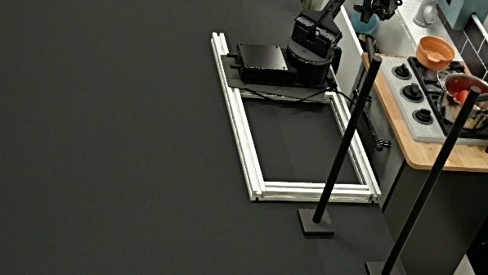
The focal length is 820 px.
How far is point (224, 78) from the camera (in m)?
1.71
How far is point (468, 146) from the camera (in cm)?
178.7
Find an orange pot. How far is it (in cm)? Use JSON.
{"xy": [427, 52], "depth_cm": 194.2}
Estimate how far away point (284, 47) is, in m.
1.90
